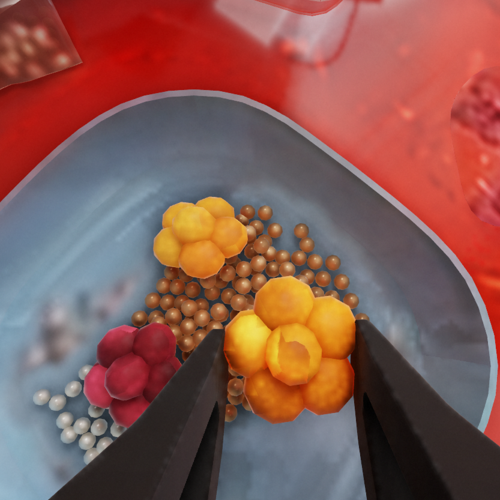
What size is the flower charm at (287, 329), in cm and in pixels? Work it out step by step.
Actual span ≈ 2.9 cm
Edge pixels: (279, 277), (302, 411)
Apparent span = √((302 − 279)² + (411 − 277)²) = 136 px
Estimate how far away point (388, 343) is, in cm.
7.7
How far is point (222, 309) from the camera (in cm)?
11.8
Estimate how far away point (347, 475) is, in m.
0.12
